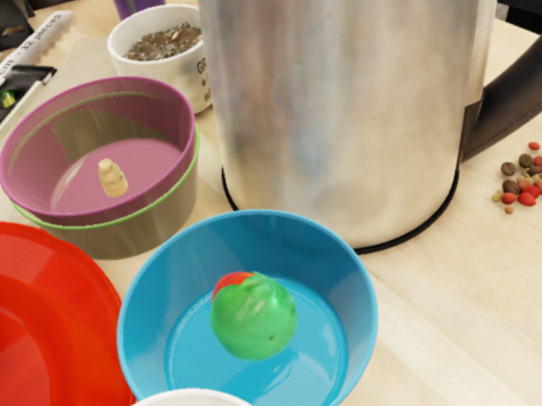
Which is the more faraway one, point [350, 403] or point [539, 212]? Format: JSON
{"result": "point [539, 212]"}
what depth is the green toy at [253, 305] at
(Unit: mm) Format: JSON
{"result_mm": 245}
Camera-to-point [252, 50] range (mm)? Format: JSON
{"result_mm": 233}
From where this photo was taken, how far away is point [73, 393] (mm)? Format: JSON
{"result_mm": 261}
Point [52, 295] closer than point [299, 93]? Format: JSON
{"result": false}
From the camera, how far is point [203, 135] (mm)? Format: JSON
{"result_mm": 399}
